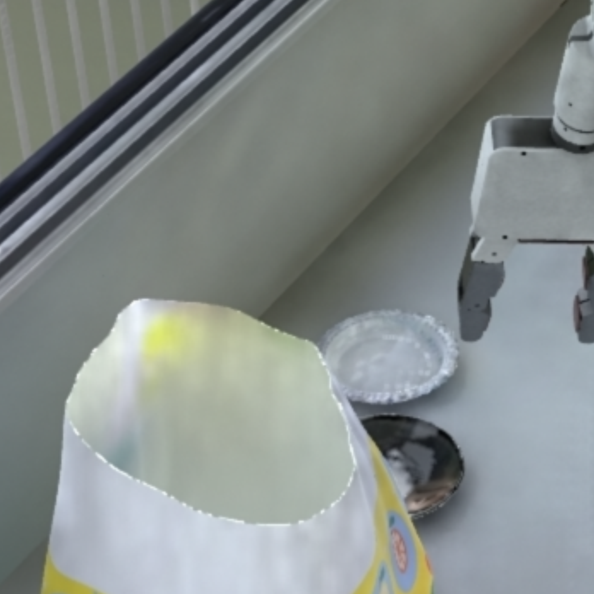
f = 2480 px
camera-to-printed bag at (273, 529) distance: 6.5 feet
spatial distance the printed bag at (273, 529) to the scalloped plate at (362, 364): 2.0 feet
3D dist point (552, 495) to point (253, 456): 1.0 feet
range to the scalloped plate at (362, 364): 8.5 feet
point (552, 495) distance to camera: 7.9 feet
point (65, 570) observed depth: 6.9 feet
